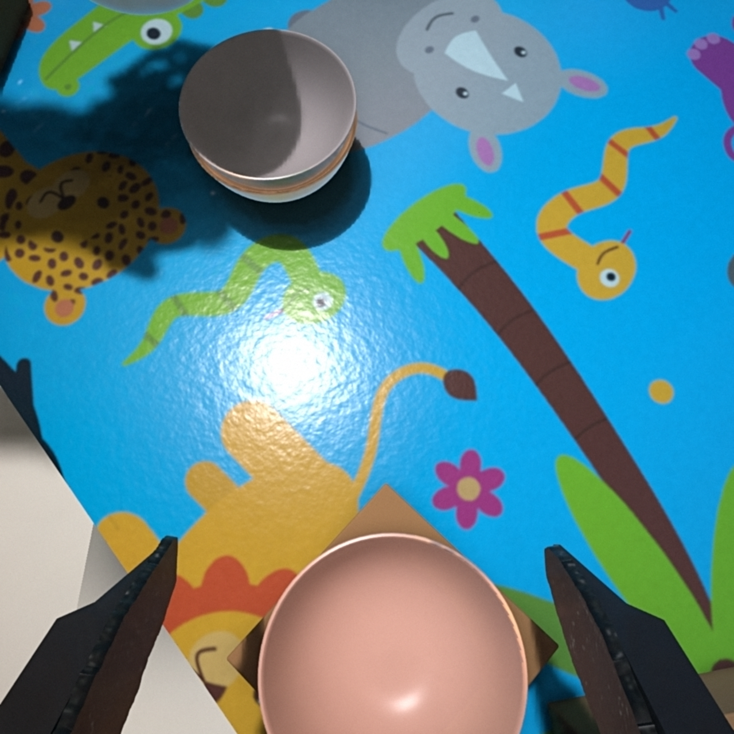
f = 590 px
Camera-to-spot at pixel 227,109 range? Approx. 28.6cm.
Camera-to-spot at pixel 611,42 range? Approx. 32.3cm.
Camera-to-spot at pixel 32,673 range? Approx. 10.3cm.
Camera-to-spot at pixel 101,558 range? Approx. 47.0cm.
